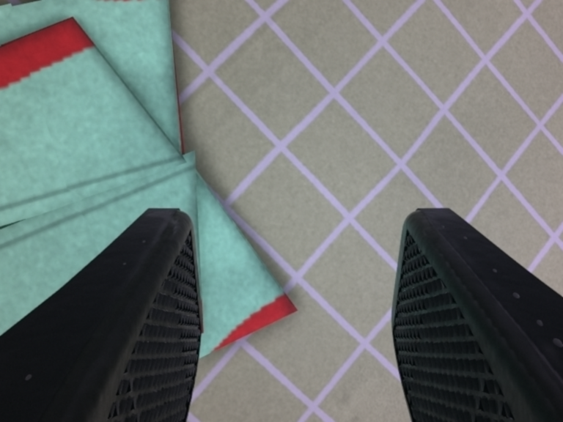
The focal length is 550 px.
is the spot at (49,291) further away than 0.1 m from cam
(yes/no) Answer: yes
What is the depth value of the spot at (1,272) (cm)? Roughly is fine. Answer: Somewhere near 21 cm.
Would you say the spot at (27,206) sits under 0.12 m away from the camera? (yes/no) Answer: no
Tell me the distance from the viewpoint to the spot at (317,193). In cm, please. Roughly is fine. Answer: It's about 26 cm away.
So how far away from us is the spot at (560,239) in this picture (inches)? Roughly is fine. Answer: I'd estimate 12 in.
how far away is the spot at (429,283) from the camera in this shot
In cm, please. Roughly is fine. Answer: Somewhere near 6 cm.
